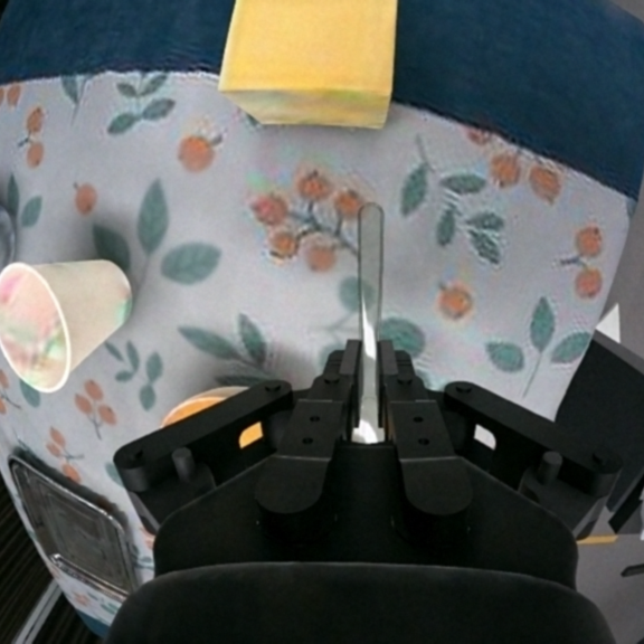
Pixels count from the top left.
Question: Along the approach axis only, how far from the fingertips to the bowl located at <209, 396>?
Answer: 2.4 centimeters or so.

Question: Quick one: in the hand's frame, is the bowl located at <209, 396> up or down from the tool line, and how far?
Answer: It's 3.1 centimeters down in the gripper's frame.

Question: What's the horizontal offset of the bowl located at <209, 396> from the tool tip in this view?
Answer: Something like 8.9 centimeters left.

